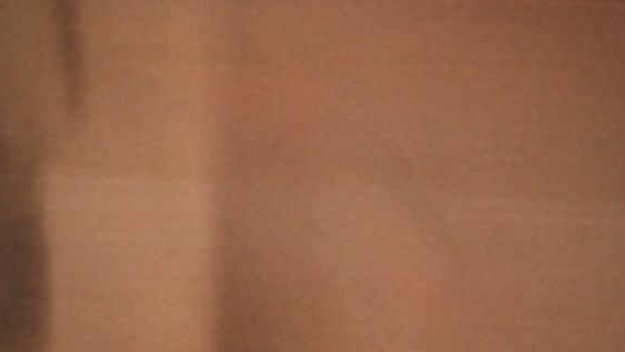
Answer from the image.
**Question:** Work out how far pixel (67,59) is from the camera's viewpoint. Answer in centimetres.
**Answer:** Looks like 14.8 cm.

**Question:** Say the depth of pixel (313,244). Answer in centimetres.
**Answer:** 14.9 cm, roughly.

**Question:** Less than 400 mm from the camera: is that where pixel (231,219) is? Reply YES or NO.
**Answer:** YES

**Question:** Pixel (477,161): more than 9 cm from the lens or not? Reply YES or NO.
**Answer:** YES

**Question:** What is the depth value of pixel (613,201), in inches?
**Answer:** Close to 5.8 in.

